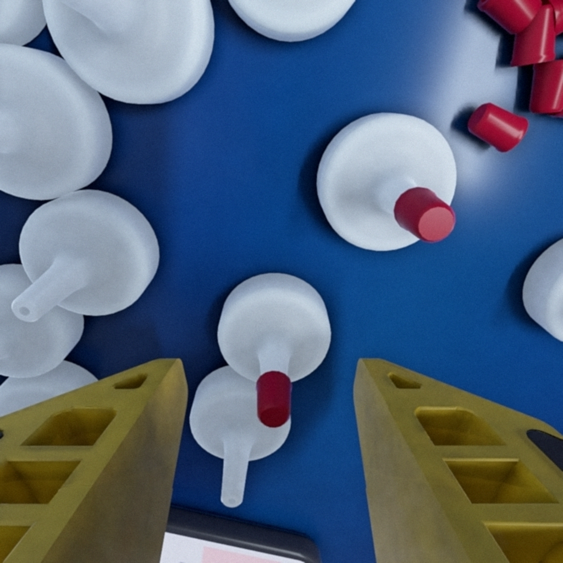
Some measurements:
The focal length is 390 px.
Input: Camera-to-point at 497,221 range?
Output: 10.6 centimetres
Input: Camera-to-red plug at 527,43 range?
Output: 8.3 centimetres
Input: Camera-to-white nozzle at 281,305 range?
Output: 10.2 centimetres
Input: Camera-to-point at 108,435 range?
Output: 6.1 centimetres
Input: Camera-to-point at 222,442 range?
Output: 12.2 centimetres
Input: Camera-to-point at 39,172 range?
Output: 8.7 centimetres
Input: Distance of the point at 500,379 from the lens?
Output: 12.9 centimetres
